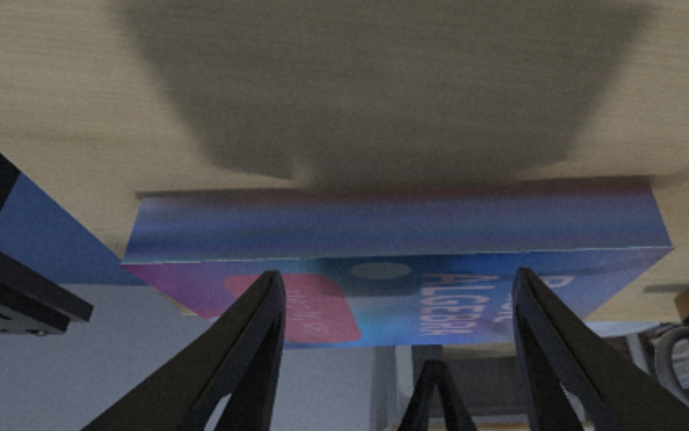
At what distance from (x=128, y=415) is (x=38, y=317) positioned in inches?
9.56

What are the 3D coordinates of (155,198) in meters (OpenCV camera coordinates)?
(-0.076, -0.007, 0.184)

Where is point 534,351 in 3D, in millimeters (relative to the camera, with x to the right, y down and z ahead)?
(59, 42, 121)

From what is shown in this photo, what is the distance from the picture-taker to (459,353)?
1.696 metres

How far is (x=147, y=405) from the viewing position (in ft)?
0.289

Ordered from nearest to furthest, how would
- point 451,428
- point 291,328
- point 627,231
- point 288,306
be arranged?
point 627,231 → point 288,306 → point 291,328 → point 451,428

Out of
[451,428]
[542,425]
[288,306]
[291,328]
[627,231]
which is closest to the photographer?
[542,425]

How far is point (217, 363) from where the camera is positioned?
0.099 metres

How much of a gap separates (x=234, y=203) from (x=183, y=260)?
0.095 ft

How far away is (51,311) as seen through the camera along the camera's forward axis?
292mm

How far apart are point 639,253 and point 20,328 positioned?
35.9 cm

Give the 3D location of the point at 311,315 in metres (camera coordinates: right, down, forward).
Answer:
(-0.016, 0.054, 0.225)

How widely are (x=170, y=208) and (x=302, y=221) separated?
55mm

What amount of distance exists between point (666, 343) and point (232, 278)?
0.264 metres

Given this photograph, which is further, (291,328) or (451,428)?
(451,428)

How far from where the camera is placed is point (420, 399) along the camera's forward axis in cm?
29.8

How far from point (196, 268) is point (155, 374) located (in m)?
0.077

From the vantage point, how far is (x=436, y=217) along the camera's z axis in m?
0.159

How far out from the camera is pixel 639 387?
7.8cm

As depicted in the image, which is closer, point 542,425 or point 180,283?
point 542,425

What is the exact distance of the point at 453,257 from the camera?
15.3 centimetres

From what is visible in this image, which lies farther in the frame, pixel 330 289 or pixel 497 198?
pixel 330 289

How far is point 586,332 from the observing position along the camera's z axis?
0.095 m
